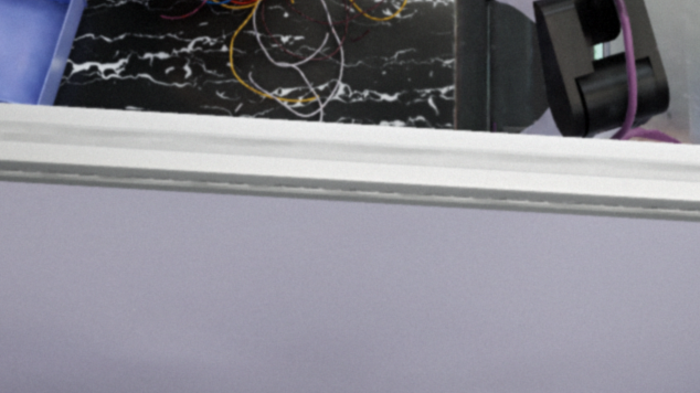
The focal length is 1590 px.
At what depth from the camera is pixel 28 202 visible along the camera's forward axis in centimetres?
85.0

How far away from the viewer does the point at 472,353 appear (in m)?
1.09

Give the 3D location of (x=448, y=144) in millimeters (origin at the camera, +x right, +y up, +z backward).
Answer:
(47, 25, -760)

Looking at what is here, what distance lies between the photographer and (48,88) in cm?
173.6

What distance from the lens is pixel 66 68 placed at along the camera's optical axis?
71.00 inches

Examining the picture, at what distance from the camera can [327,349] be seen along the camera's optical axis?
1102mm

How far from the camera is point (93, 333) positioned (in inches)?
43.04

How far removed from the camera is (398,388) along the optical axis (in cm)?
119.8

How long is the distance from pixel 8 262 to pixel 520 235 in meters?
0.31

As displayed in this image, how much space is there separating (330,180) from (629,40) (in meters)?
0.65

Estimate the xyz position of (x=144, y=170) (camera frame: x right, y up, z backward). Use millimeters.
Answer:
(-97, 12, -751)

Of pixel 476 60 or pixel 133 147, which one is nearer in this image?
pixel 133 147

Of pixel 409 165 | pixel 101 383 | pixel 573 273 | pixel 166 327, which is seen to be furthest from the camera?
pixel 101 383

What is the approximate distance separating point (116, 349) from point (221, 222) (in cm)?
29.7

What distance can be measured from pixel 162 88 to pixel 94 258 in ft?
2.89

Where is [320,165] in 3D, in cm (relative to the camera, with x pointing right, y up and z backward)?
(-1.4, 1.5, -75.3)

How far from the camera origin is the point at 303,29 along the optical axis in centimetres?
183.5

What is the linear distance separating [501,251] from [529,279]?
2.13 inches

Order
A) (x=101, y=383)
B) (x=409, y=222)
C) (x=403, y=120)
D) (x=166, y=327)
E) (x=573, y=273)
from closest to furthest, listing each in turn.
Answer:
(x=409, y=222) → (x=573, y=273) → (x=166, y=327) → (x=101, y=383) → (x=403, y=120)

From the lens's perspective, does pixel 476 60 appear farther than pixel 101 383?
Yes

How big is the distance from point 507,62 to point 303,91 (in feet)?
0.78

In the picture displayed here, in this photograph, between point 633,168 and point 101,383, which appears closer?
point 633,168

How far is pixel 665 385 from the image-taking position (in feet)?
3.78
